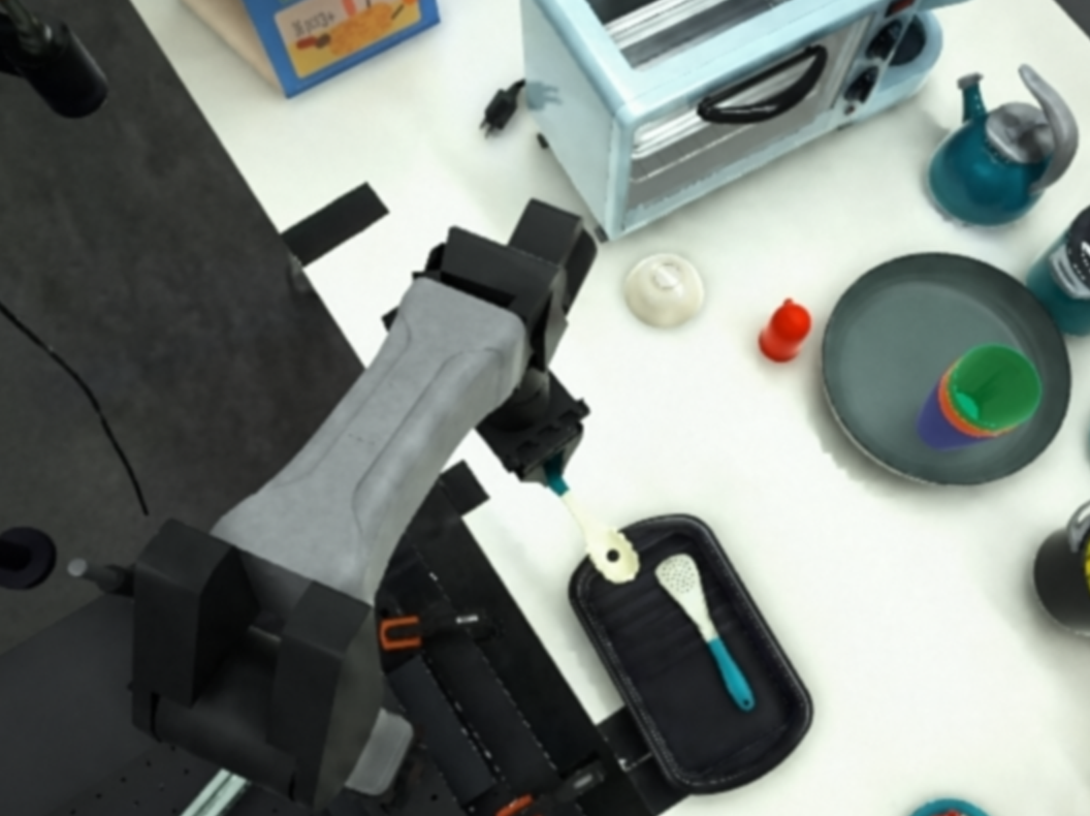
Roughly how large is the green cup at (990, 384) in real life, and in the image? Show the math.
Real span ≈ 7.9 cm
Edges: (962, 356), (1025, 420)
Span in pixels = √((1025 - 962)² + (420 - 356)²) = 90 px
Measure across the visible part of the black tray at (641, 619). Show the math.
Real span ≈ 25.8 cm
Edges: (623, 527), (760, 778)
Span in pixels = √((760 - 623)² + (778 - 527)²) = 286 px
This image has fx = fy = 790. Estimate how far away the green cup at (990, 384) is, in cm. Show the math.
Distance from the camera = focal length × real span / span in pixels = 790 × 7.9 / 90 = 69.3 cm
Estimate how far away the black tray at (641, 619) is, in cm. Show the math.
Distance from the camera = focal length × real span / span in pixels = 790 × 25.8 / 286 = 71.3 cm
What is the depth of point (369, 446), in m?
0.351
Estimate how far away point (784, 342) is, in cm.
78.6
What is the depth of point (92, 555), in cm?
155.4
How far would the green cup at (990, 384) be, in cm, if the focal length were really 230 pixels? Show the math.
Distance from the camera = focal length × real span / span in pixels = 230 × 7.9 / 90 = 20.2 cm
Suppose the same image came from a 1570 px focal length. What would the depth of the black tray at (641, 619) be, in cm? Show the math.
Distance from the camera = focal length × real span / span in pixels = 1570 × 25.8 / 286 = 141.6 cm
